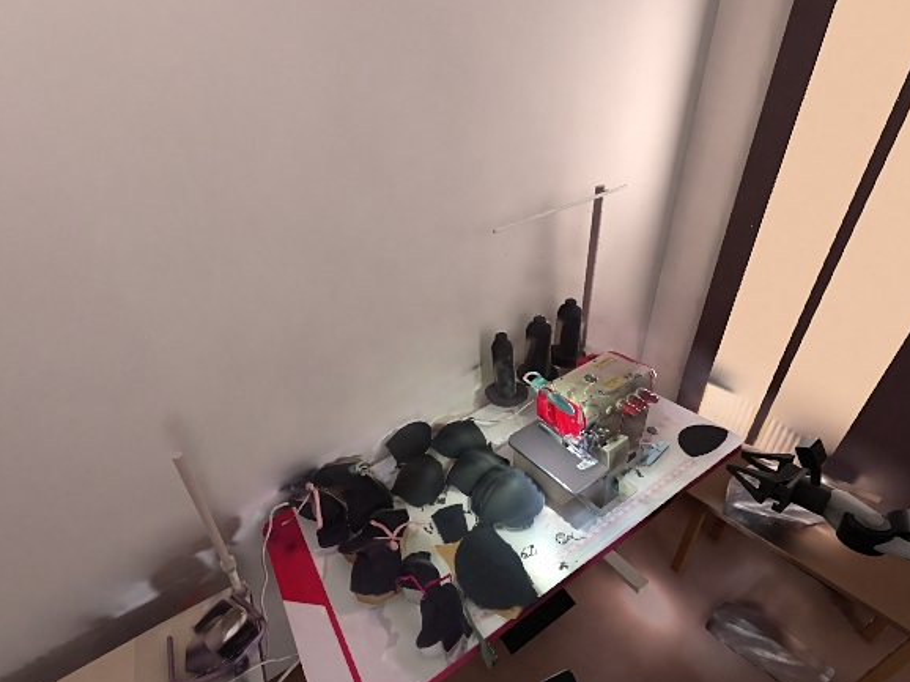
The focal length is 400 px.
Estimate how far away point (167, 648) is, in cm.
85.8
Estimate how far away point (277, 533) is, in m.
1.041
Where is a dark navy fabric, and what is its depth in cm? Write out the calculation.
Location: (482, 581)
Edges: (469, 598), (516, 555)
Apparent size = √((516 - 469)² + (598 - 555)²) = 64 px
True size ≈ 13.9 cm
Distance from the camera = focal length · true size / apparent size = 400 · 13.9 / 64 = 86.9 cm
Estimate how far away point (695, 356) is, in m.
1.527
